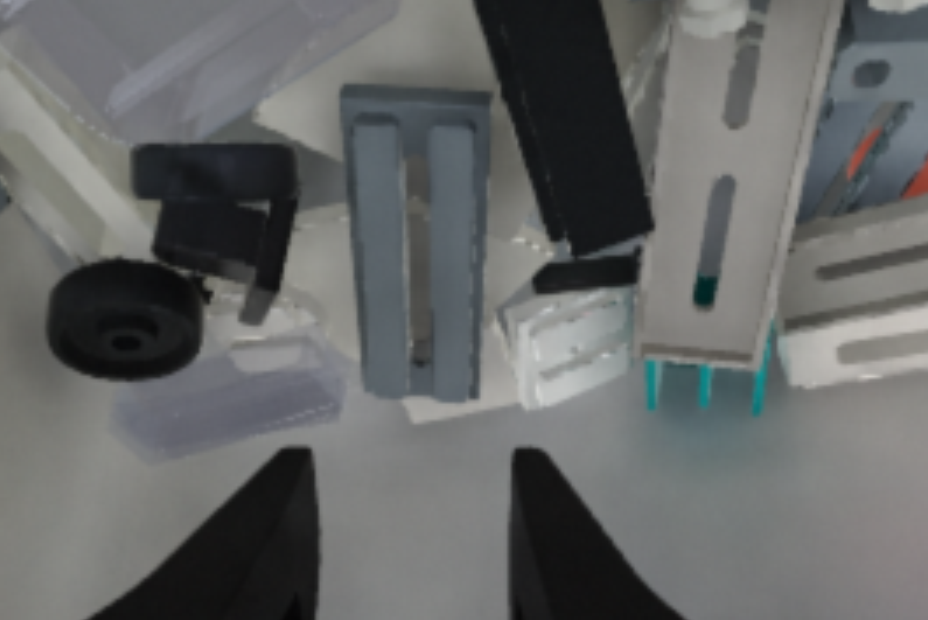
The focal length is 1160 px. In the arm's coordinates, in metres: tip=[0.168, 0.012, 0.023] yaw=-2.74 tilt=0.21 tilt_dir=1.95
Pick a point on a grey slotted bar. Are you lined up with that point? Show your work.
Grey slotted bar: pixel (460, 152)
Going straight down, the gripper lands at: (426, 235)
Offset right in the image ≈ 0.004 m
Offset up in the image ≈ 0.021 m
Image right, in the arm's axes = (cos(yaw), sin(yaw)) = (cos(-2.74), sin(-2.74)) = (-0.920, -0.391)
Image up, in the arm's axes = (-sin(yaw), cos(yaw)) = (0.391, -0.920)
Move = offset right * image right + offset up * image up = 0.004 * (-0.920, -0.391) + 0.021 * (0.391, -0.920) = (0.005, -0.021) m
Goal = tip + move = (0.168, 0.012) + (0.005, -0.021) = (0.173, -0.009) m
Distance to move = sqrt(0.005^2 + (-0.021)^2) = 0.022 m
Lined up (within 0.02 m)? 0.022 >= 0.02, so no
